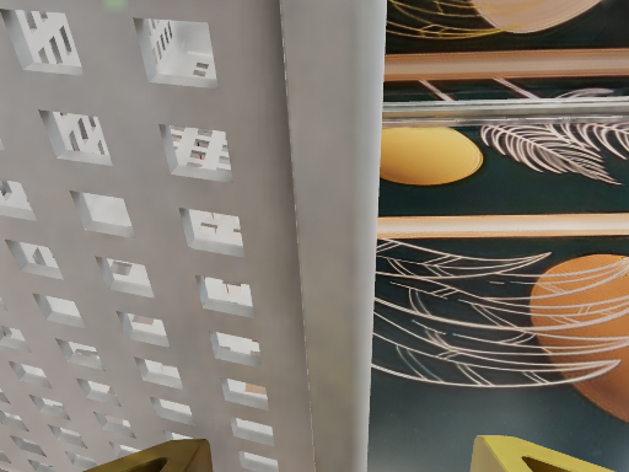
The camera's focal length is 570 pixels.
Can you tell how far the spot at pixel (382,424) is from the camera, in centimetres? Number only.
52.5
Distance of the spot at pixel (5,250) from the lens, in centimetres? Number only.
7.9
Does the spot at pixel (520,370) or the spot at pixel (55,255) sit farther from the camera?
spot at pixel (520,370)
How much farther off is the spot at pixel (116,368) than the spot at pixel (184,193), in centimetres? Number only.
2.9
